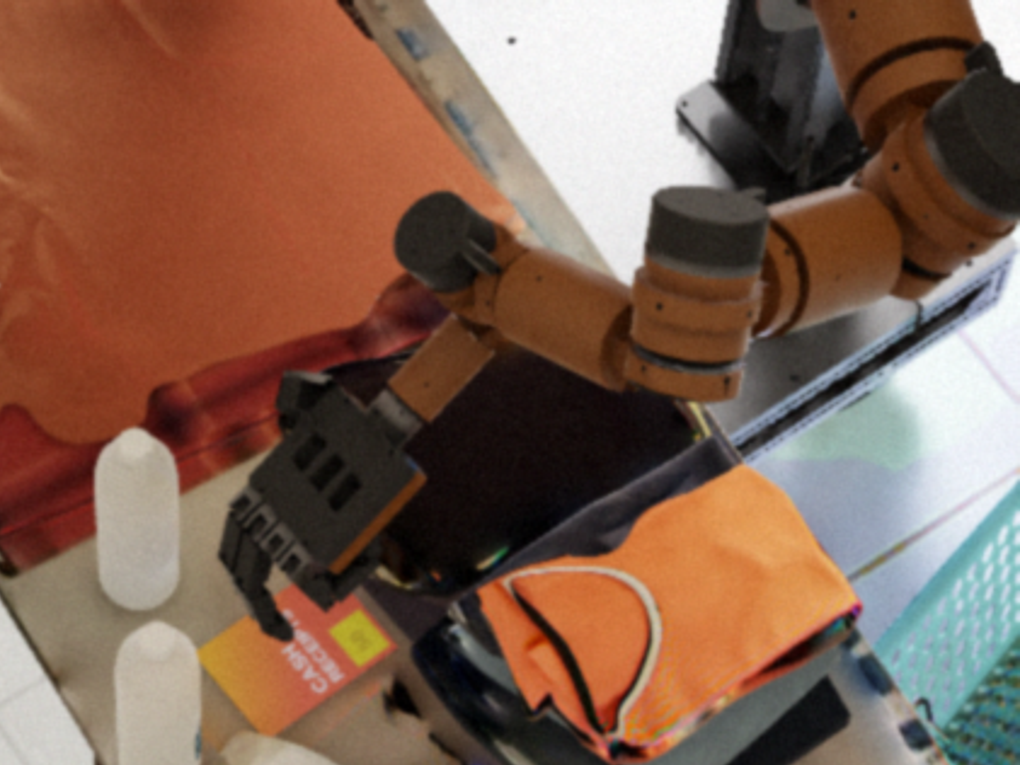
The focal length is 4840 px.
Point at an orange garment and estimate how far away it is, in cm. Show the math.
Pixel: (669, 589)
Edge pixels: (518, 696), (821, 545)
Apparent size = √((821 − 518)² + (696 − 545)²) = 339 px
Physical size ≈ 31.4 cm
Depth = focal length × physical size ÷ apparent size = 4840 × 31.4 ÷ 339 = 448.3 cm
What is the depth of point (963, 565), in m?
5.20
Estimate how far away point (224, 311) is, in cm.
465.8
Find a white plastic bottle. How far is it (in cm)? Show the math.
Pixel: (161, 710)
Edge pixels: (116, 711), (200, 711)
Apparent size = 200 − 116 = 84 px
Physical size ≈ 7.5 cm
Depth = focal length × physical size ÷ apparent size = 4840 × 7.5 ÷ 84 = 432.1 cm
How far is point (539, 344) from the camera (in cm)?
407.9
